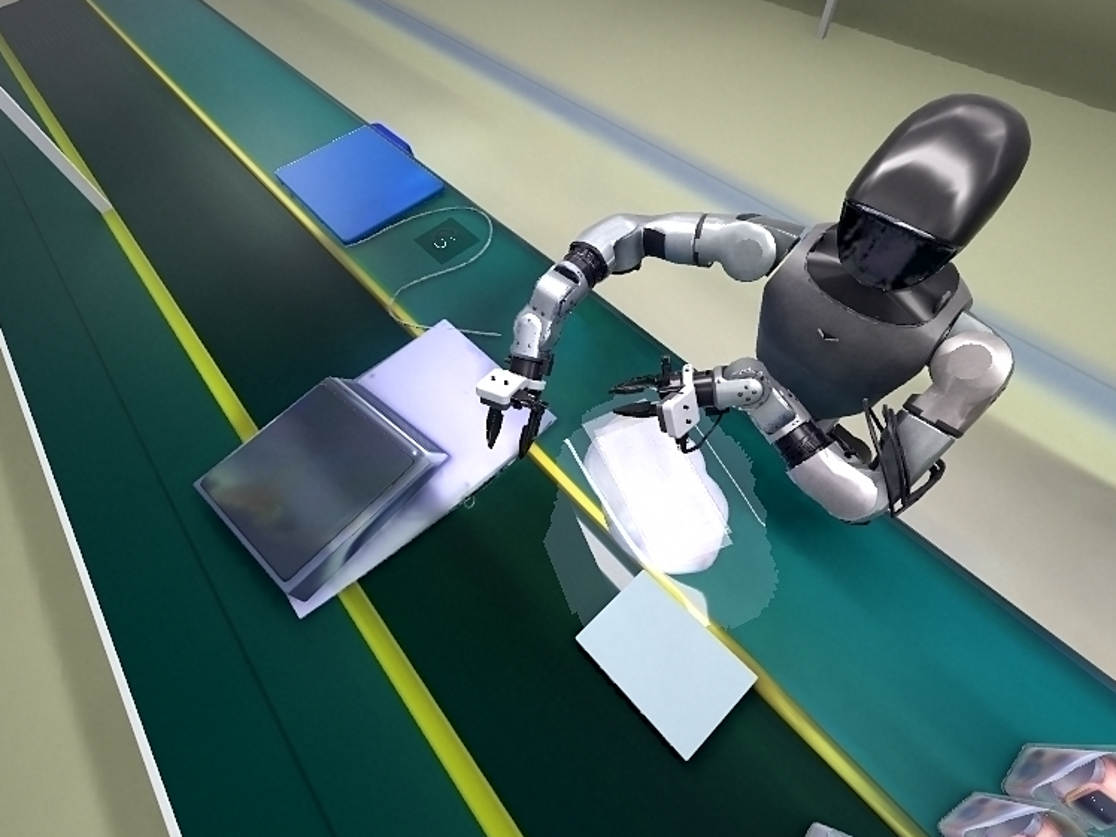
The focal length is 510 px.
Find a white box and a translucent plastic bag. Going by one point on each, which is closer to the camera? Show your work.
White box: at (703, 672), depth ≈ 66.7 cm
Translucent plastic bag: at (649, 485), depth ≈ 79.9 cm
Compare the depths: 66.7 < 79.9
Answer: white box
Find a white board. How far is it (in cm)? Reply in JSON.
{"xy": [408, 385], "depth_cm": 96.1}
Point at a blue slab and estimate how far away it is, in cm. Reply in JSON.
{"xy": [351, 191], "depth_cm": 125.8}
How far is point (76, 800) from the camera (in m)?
1.363
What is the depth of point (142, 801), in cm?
134.7
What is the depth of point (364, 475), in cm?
80.5
